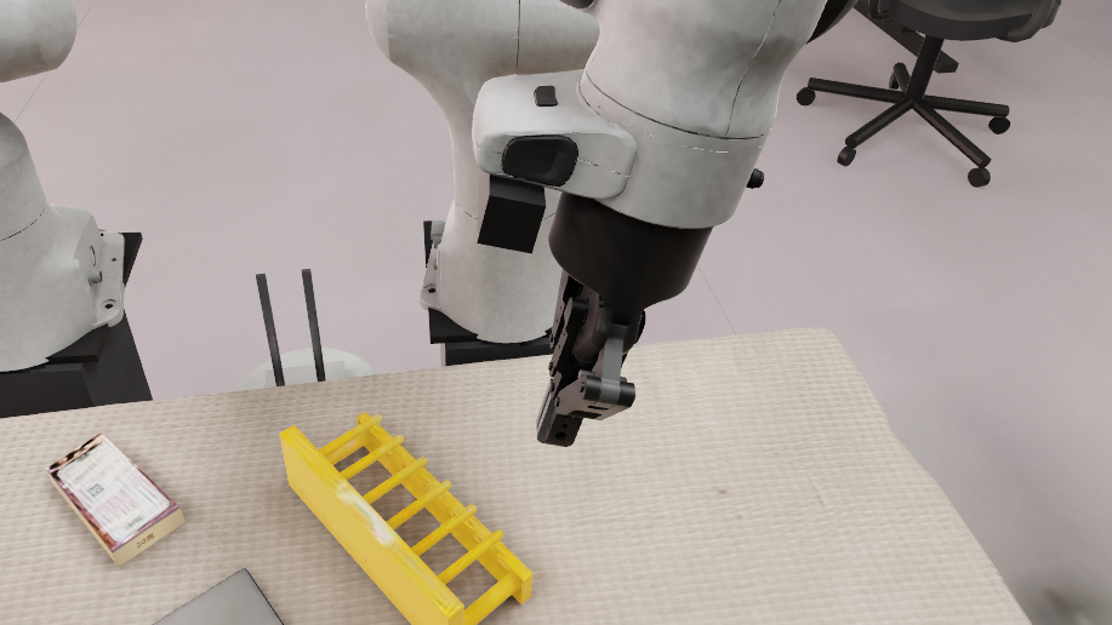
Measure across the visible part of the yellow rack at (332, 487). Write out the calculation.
True span ≈ 18.6 cm
Opposite edges: (335, 439), (488, 614)
Span in the image = sqrt((488 - 335)^2 + (614 - 439)^2) = 232 px
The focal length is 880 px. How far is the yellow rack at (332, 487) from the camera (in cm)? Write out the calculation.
Distance = focal length * true span / span in the image = 880 * 18.6 / 232 = 70.6 cm
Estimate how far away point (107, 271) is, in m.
0.96
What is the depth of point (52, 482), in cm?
75.1
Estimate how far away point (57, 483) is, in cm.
73.1
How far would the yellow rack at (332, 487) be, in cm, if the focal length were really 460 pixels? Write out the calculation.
Distance = focal length * true span / span in the image = 460 * 18.6 / 232 = 36.9 cm
